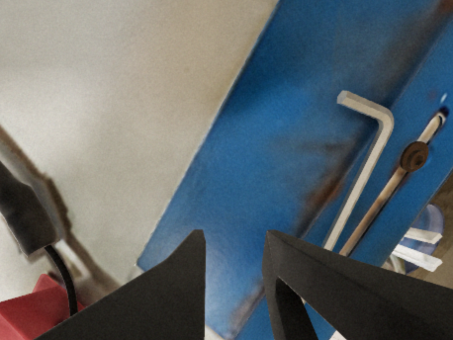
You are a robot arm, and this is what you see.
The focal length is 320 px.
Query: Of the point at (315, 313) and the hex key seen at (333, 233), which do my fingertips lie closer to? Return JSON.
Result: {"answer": "hex key seen at (333, 233)"}
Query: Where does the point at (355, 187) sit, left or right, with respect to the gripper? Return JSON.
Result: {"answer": "right"}
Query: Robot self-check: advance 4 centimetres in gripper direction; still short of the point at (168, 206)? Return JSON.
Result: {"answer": true}
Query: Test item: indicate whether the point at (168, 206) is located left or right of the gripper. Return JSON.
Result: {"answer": "left"}
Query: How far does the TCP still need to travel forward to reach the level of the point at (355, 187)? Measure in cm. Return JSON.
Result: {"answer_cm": 5.0}
